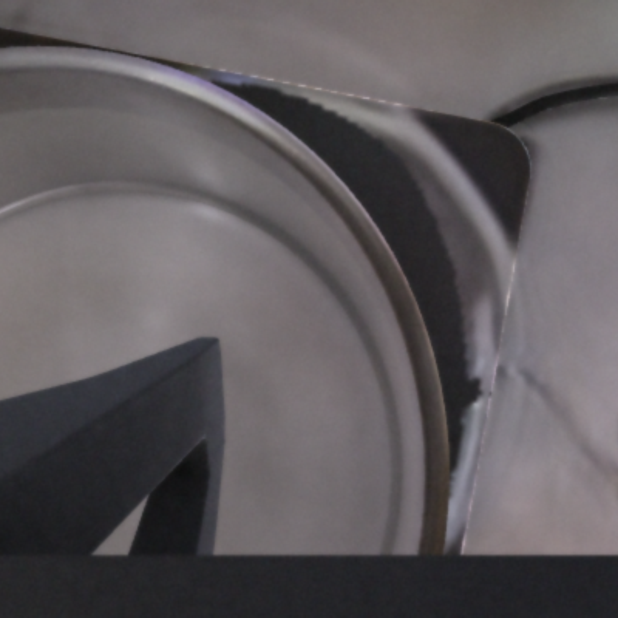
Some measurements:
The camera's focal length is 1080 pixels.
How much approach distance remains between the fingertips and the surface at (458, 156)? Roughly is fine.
34 cm

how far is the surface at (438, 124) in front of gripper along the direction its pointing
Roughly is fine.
34 cm

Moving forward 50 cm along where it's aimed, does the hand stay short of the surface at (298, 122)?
No

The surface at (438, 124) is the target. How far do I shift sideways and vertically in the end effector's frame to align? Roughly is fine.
3 cm right and 7 cm down

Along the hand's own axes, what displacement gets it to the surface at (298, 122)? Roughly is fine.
3 cm left, 7 cm down and 34 cm forward

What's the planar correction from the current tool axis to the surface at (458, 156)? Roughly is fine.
4 cm right and 8 cm down

